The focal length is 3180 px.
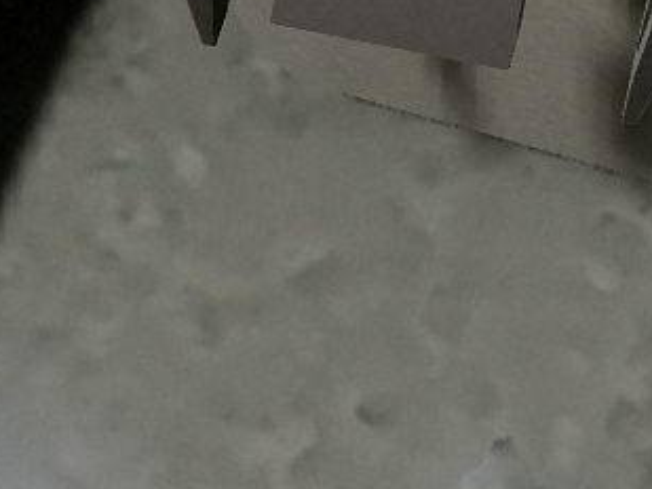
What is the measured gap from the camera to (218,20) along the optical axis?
26.85 inches

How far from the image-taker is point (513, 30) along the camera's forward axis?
21.47 inches

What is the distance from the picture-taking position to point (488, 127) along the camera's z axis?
1.117 meters

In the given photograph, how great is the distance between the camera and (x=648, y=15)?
0.676 meters
